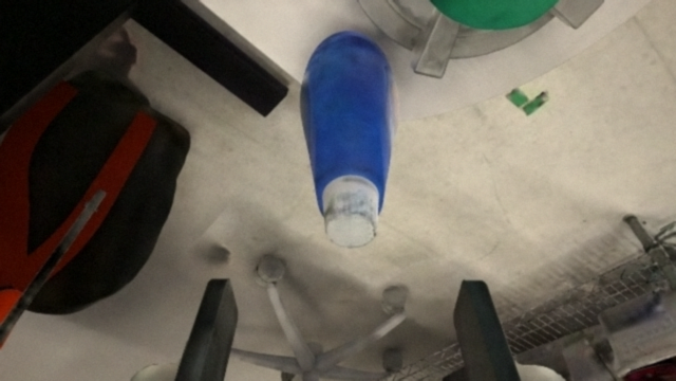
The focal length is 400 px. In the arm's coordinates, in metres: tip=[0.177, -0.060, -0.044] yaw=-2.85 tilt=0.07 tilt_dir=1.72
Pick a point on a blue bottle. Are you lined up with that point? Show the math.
Blue bottle: pixel (331, 90)
Spot straight below the gripper: (347, 232)
Gap right in the image: about -0.007 m
Gap up in the image: about 0.027 m
Image right, in the arm's axes = (cos(yaw), sin(yaw)) = (cos(-2.85), sin(-2.85)) = (-0.958, -0.287)
Image up, in the arm's axes = (-sin(yaw), cos(yaw)) = (0.287, -0.958)
Move = gap right * image right + gap up * image up = -0.007 * (-0.958, -0.287) + 0.027 * (0.287, -0.958) = (0.014, -0.024) m
New position = tip + move = (0.177, -0.060) + (0.014, -0.024) = (0.191, -0.084) m
Length of the move = sqrt(0.014^2 + (-0.024)^2) = 0.028 m
Lined up (within 0.02 m)? 0.028 >= 0.02, so no
